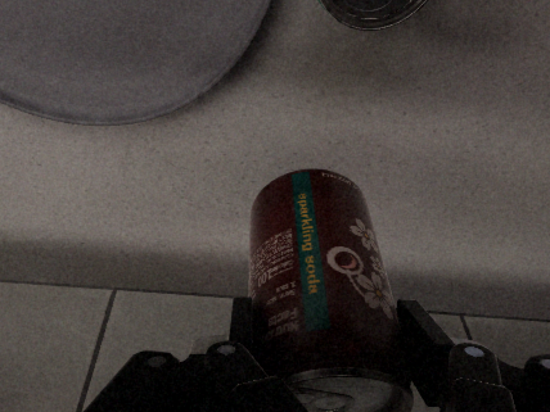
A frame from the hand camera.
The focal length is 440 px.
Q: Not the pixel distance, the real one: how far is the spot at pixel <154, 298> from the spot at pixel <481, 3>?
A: 39.3 centimetres.
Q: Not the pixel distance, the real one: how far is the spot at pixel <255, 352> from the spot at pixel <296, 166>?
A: 24.6 centimetres.
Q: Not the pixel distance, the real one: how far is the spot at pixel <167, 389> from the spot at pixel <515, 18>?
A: 31.7 centimetres.
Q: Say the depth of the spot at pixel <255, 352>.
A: 14.5 centimetres.
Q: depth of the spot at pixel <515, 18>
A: 30.3 centimetres.
